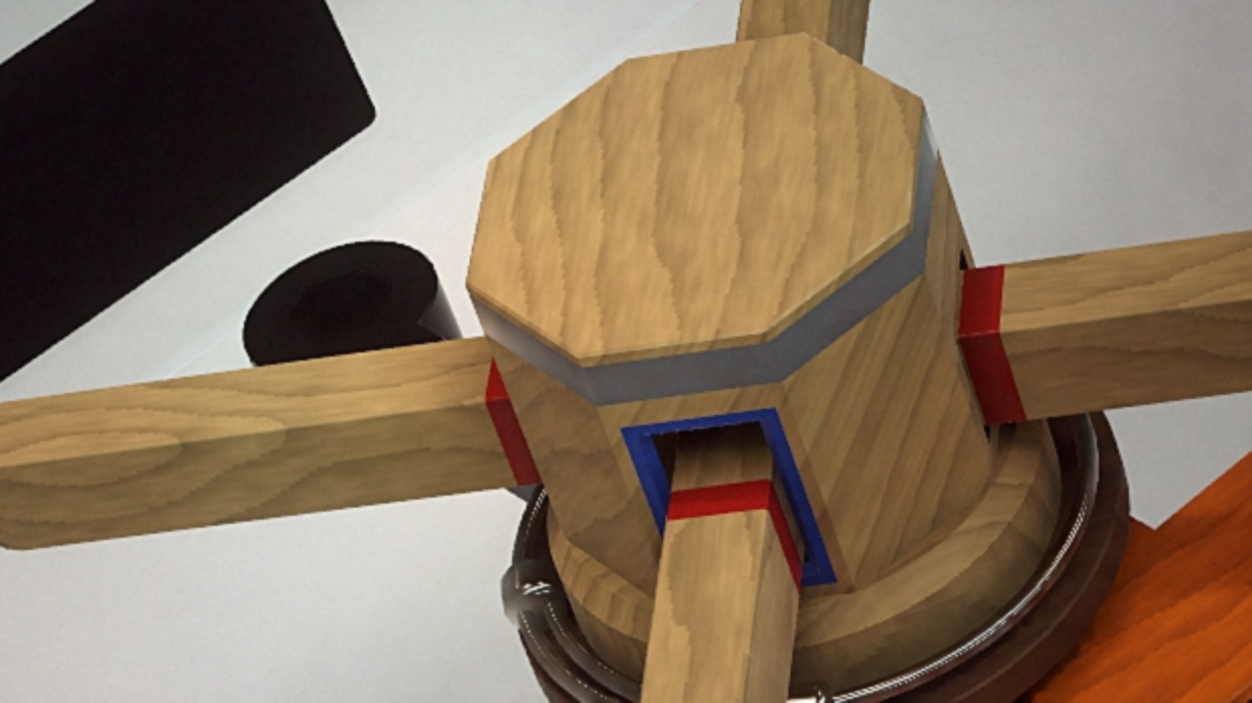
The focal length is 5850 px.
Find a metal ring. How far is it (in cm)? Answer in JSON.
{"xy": [539, 611], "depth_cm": 57.6}
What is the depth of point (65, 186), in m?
0.866
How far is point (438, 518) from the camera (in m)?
0.782
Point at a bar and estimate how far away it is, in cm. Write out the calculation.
Pixel: (27, 448)
Opposite edges: (222, 373), (241, 521)
Size in pixels = sqrt((241 - 222)^2 + (521 - 373)^2) = 149 px
Physical size ≈ 1.5 cm
Depth = focal length * physical size / size in pixels = 5850 * 1.5 / 149 = 58.9 cm
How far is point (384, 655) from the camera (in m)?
0.765
